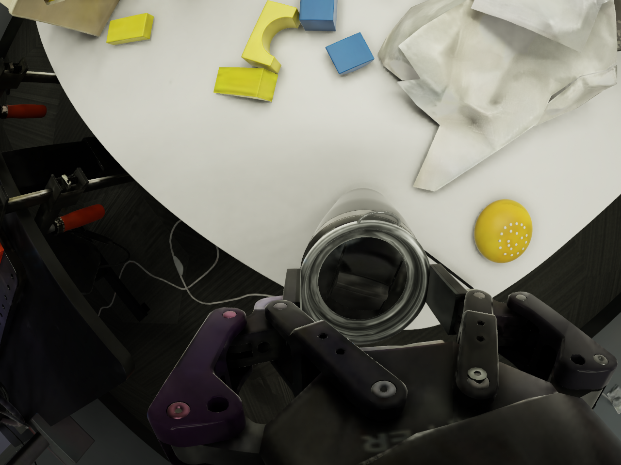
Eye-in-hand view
How far is the yellow block seen at [258, 80] from point [310, 333]?
Answer:
approx 9.5 inches
Give the depth of the crumpled white sheet seen at [472, 93] relative to the camera.
Answer:
That's 8.7 inches.
Looking at this photo, what's the depth of the yellow block seen at [258, 80]?
Answer:
Close to 10.2 inches.
I'm trying to tell which is farther from the camera, the toy bun seen at [494, 225] or point [310, 333].
Answer:
The toy bun seen at [494, 225] is deeper.
For this image, determine the depth of the small blue block seen at [349, 58].
Answer:
The camera is 9.8 inches from the small blue block seen at [349, 58].
So which is further, point [486, 370] or point [184, 208]?
Answer:
Probably point [184, 208].
How far does the camera sit from point [96, 208]?
Answer:
It's roughly 14.6 inches from the lens.
